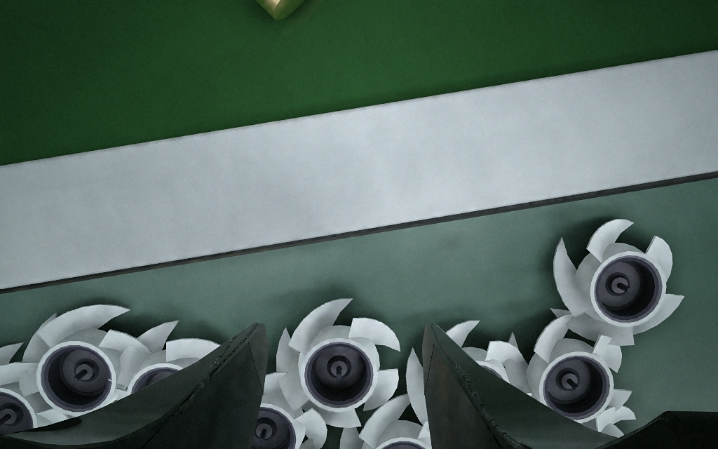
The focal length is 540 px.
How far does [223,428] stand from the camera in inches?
4.36

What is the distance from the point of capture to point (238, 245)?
0.611ft

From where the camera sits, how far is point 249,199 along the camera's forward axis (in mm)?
184

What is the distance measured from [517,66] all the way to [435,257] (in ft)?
0.24

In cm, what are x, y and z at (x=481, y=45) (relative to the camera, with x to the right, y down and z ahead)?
(4.2, -6.2, 18.7)

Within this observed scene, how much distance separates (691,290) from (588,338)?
0.04 meters

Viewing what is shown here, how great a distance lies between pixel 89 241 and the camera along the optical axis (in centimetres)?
18.4

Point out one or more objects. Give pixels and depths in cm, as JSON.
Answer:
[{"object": "white bladed wheel", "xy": [327, 369], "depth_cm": 18.3}, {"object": "white rotor", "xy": [67, 354], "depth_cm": 18.0}]

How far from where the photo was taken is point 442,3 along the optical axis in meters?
0.18

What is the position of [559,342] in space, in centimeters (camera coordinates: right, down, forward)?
(6.9, 4.0, 18.4)

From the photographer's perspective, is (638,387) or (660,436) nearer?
(660,436)

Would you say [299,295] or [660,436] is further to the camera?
[299,295]

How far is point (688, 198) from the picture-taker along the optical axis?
190 mm

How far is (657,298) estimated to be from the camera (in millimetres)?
177

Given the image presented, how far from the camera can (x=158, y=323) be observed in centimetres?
18.9

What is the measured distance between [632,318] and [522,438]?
127 millimetres

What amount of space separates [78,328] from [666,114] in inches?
8.31
